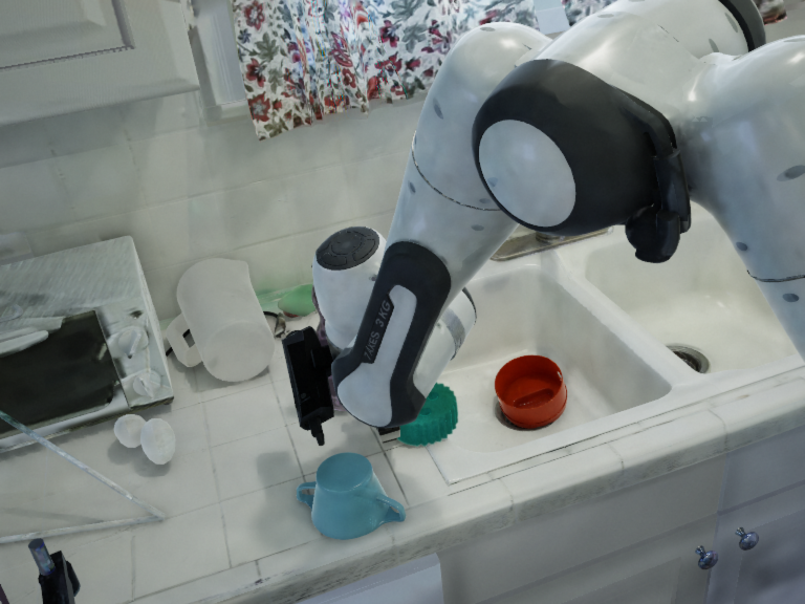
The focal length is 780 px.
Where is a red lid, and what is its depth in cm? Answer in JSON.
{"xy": [528, 385], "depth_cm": 143.5}
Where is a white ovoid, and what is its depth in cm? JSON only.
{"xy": [154, 433], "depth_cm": 103.3}
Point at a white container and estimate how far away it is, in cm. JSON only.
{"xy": [243, 339], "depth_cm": 118.2}
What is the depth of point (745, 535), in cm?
116.4
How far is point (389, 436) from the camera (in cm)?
99.0
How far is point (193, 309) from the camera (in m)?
1.233
